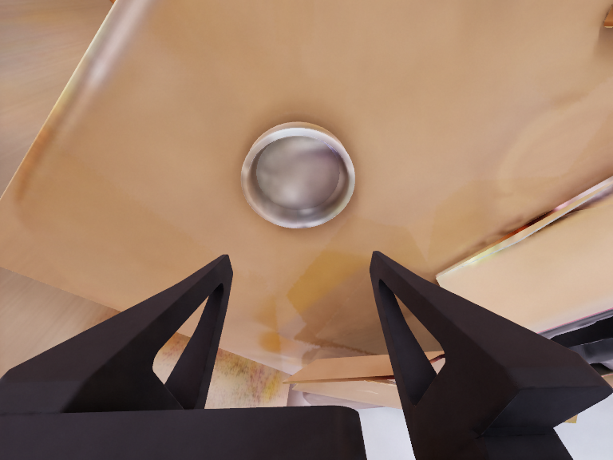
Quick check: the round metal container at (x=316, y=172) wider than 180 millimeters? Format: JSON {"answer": false}
